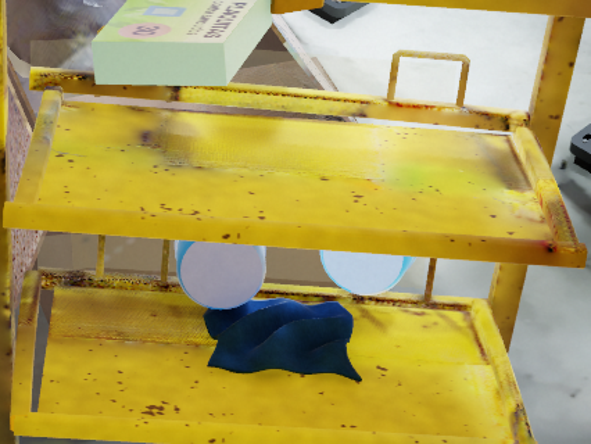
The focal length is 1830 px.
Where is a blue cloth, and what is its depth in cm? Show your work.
Location: (298, 329)
Endpoints: (209, 333), (349, 341)
Span in the image = √((349 − 209)² + (341 − 333)²) = 140 px
Actual span ≈ 8.7 cm
Depth = focal length × actual span / span in the image = 1830 × 8.7 / 140 = 113.7 cm
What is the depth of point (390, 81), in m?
1.089
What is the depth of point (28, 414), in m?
1.035
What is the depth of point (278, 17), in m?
1.339
